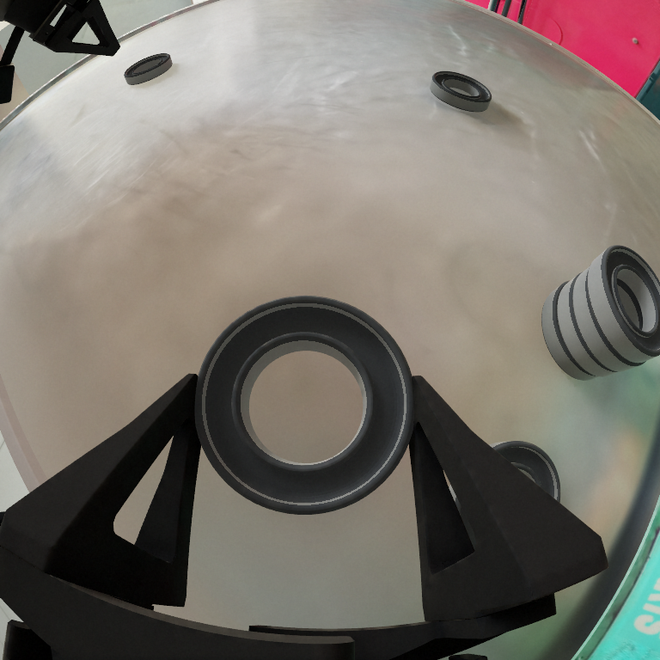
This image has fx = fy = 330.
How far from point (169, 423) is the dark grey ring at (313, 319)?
~0.061 m
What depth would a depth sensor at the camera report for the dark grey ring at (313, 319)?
~0.117 m
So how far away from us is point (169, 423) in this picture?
~0.082 m
